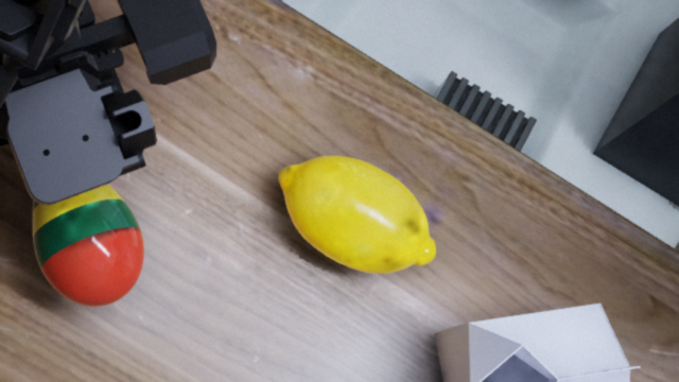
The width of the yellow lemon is 6.8 centimeters.
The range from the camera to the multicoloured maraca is 93.4 centimeters.
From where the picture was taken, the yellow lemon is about 98.0 centimeters away.
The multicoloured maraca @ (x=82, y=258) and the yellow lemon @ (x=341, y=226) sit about 14.4 centimeters from each other.
